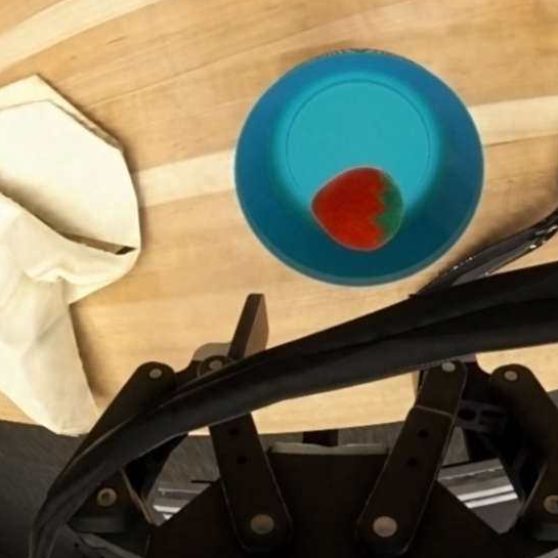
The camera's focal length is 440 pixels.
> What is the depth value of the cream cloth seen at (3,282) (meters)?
approx. 0.299 m
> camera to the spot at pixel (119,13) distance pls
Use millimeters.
approx. 229 mm
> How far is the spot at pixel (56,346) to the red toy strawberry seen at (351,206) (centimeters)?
approx. 29.7 cm
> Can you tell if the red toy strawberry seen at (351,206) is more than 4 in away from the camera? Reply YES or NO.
YES
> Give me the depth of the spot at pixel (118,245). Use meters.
approx. 0.320 m
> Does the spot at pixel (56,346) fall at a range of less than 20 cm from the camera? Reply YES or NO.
NO
